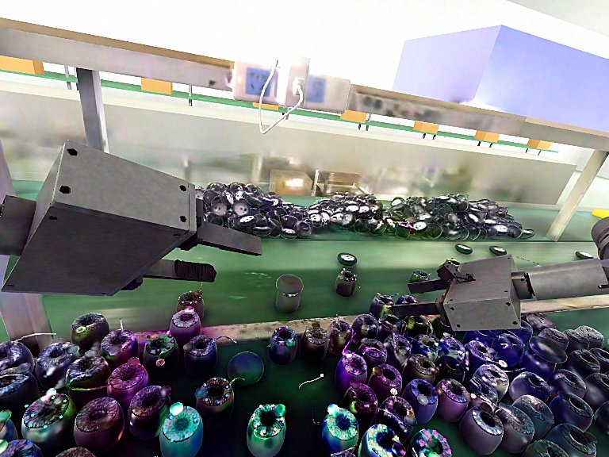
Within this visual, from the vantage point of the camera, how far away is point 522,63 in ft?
1.780

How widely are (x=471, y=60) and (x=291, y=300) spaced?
1.929 feet

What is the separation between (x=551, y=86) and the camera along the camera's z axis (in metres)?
0.584

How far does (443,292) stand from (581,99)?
1.749 ft

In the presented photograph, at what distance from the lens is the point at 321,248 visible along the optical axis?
0.949m

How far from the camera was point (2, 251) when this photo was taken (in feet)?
0.633

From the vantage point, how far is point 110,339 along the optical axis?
1.501 ft

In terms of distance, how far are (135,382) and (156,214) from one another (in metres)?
0.333

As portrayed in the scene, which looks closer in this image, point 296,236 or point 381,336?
point 381,336

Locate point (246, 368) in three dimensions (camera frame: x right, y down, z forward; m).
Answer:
(-0.095, 0.229, 0.483)

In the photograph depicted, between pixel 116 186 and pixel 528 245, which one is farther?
pixel 528 245

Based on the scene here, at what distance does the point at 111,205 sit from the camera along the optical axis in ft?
0.582

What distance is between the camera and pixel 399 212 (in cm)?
129.6

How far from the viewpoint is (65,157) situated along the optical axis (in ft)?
0.556

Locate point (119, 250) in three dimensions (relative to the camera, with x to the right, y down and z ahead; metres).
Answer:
(-0.137, 0.016, 0.218)

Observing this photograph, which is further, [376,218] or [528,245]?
[528,245]

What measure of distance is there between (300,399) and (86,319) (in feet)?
1.225
